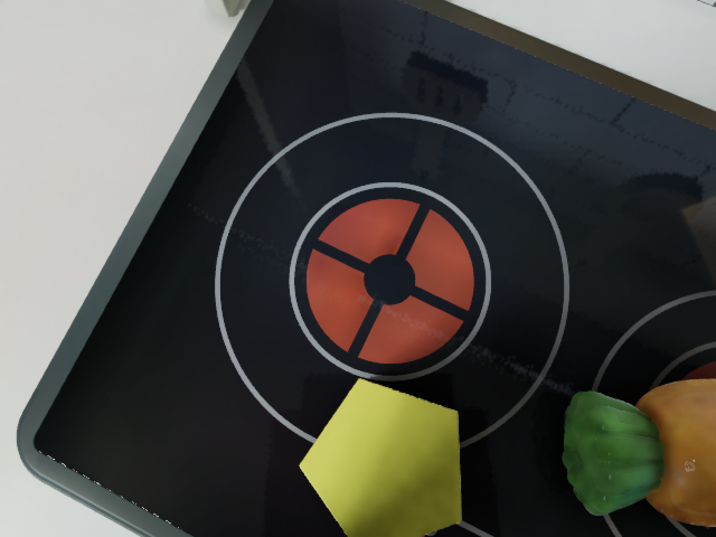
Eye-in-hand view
Operator: Is the distance from the camera to the yellow block seen at x=387, y=459 greater than the distance to the surface at x=603, y=293? Answer in JSON.
Robot: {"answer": false}
Operator: What is the distance between the camera and the surface at x=99, y=76? Answer in centimeters. A rough figure will do. Answer in JSON.
Robot: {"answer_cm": 23}
Operator: What's the camera depth reading for the surface at x=502, y=454? Answer in centimeters. A rough figure will do. Answer in JSON.
Robot: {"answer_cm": 20}
